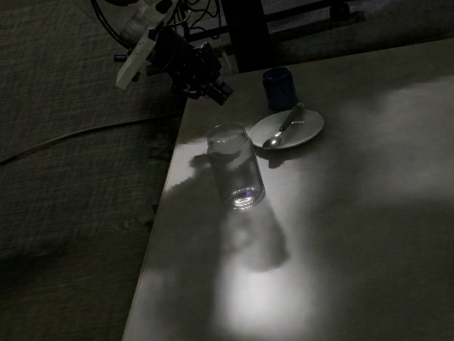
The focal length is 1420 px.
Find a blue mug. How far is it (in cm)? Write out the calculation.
Pixel: (283, 94)
Endpoints: (264, 92), (294, 85)
Size in pixels = √((294 − 264)² + (92 − 85)²) = 31 px
Physical size ≈ 5.8 cm
Depth = focal length × physical size / size in pixels = 1420 × 5.8 / 31 = 265.7 cm
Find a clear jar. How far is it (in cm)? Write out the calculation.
Pixel: (235, 146)
Endpoints: (223, 124), (245, 208)
Size in pixels = √((245 − 223)² + (208 − 124)²) = 87 px
Physical size ≈ 14.9 cm
Depth = focal length × physical size / size in pixels = 1420 × 14.9 / 87 = 243.2 cm
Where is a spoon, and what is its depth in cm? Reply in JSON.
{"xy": [294, 114], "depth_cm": 263.6}
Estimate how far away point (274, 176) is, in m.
2.508
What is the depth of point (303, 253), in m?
2.274
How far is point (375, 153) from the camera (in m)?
2.487
